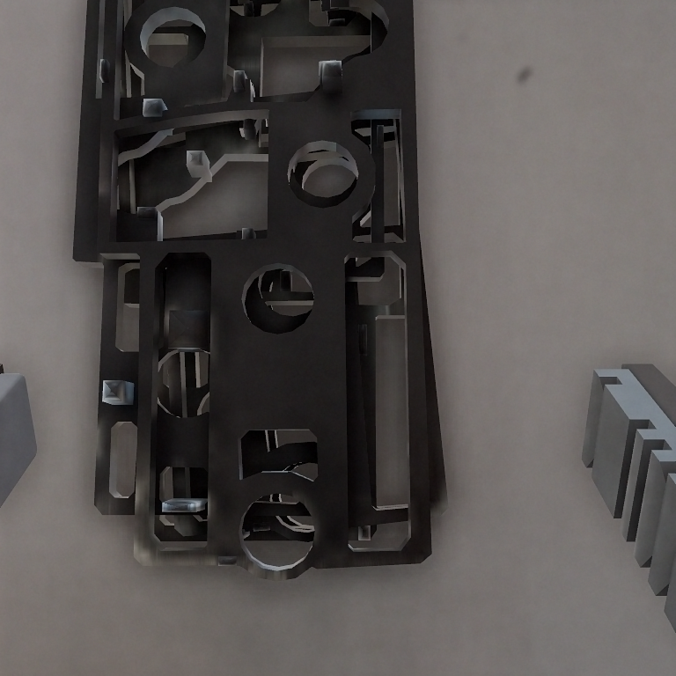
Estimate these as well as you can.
Along the viewing direction, how far away is point (414, 176)?
The depth of point (414, 176) is 10.9cm.

Say the depth of point (341, 20).
The estimated depth of point (341, 20) from the camera is 12.8cm.

Estimate depth: point (235, 561).
In this image, the depth of point (235, 561) is roughly 10.1cm.

Checking: how far is point (670, 396) from point (414, 176)?
The real-world distance between point (670, 396) and point (414, 176) is approximately 4.5cm.

I need to know which of point (107, 332) and point (670, 396) is farther from the camera.
Comparing how far point (107, 332) and point (670, 396) are from the camera, the farther is point (107, 332).

I'd like the distance from the camera to point (297, 317).
Seen from the camera, point (297, 317) lies at a depth of 11.4cm.

